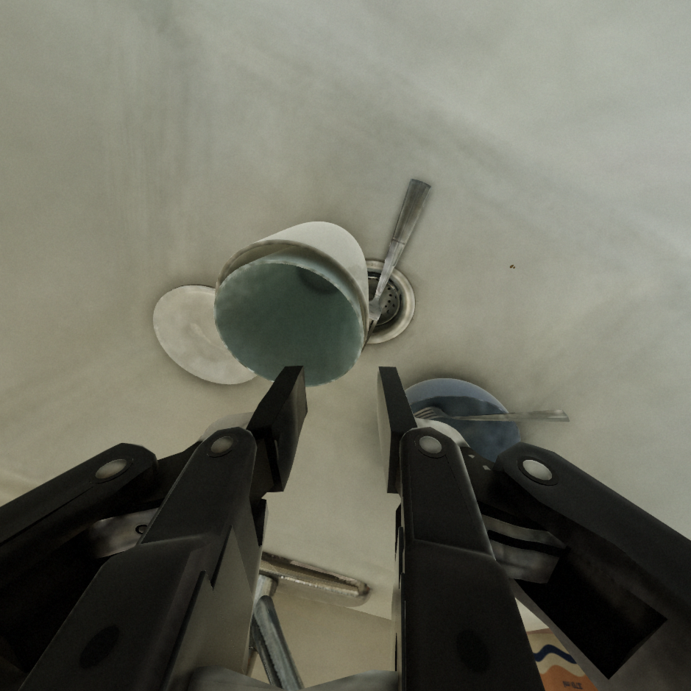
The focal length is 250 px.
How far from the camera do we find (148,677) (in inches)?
0.87

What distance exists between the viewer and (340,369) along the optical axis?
17.0cm

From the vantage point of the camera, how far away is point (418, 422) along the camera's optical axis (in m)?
0.067

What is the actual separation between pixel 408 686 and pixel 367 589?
13.47 inches

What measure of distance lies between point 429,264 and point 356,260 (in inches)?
5.33

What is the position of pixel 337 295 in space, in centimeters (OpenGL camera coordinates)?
(-0.6, 5.1, -25.2)

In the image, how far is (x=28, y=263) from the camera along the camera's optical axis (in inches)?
7.98

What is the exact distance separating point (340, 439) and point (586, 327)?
13.34 inches

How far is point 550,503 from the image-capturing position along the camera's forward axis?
39 mm

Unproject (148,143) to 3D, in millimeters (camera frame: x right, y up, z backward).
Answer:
(-172, 178, -229)

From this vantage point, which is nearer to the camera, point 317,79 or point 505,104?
point 505,104

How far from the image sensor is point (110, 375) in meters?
0.306

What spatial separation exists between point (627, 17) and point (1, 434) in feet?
1.481

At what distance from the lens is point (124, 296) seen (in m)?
0.289

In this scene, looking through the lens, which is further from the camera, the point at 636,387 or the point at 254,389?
the point at 254,389

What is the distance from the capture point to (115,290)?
27.6 cm

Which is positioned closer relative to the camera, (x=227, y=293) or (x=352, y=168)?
(x=227, y=293)
